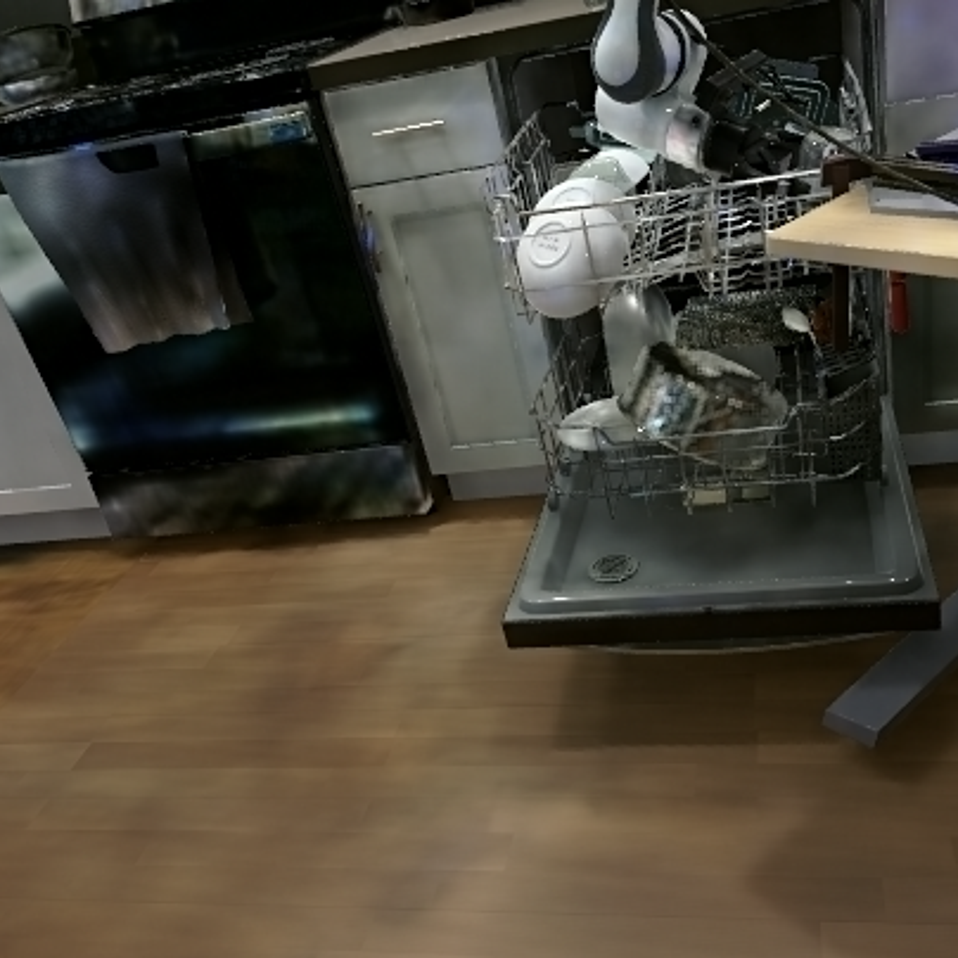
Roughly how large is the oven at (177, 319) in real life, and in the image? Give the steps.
True size ≈ 67.3 cm
Opposite edges: (142, 130), (204, 459)
Size in pixels = √((204 − 142)² + (459 − 130)²) = 335 px
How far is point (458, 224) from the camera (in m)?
1.871
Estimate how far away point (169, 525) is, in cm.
229.3
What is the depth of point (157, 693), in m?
1.872
